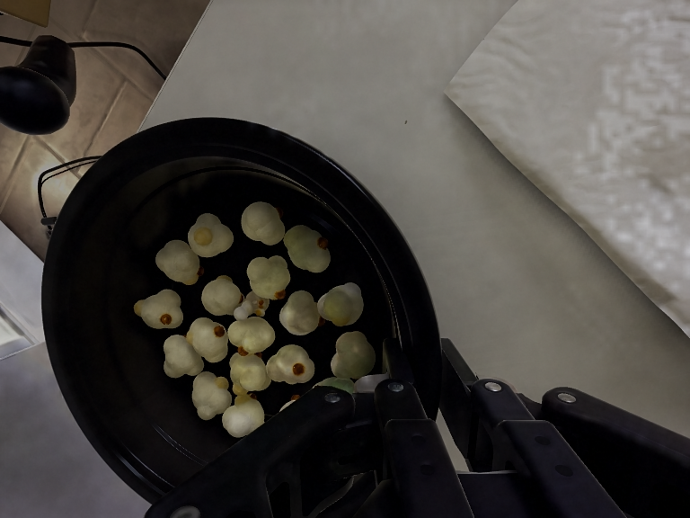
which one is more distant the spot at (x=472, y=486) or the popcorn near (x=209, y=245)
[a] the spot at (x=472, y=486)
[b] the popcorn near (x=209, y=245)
[b]
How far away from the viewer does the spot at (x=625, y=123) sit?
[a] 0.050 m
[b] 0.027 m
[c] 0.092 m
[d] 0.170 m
[d]
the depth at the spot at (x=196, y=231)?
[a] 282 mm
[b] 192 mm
[b]
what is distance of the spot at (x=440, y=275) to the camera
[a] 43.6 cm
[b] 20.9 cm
[b]
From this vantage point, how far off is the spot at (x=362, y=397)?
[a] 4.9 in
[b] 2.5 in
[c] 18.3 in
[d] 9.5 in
[a]
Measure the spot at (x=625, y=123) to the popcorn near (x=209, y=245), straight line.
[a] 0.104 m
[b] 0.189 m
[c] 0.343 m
[b]
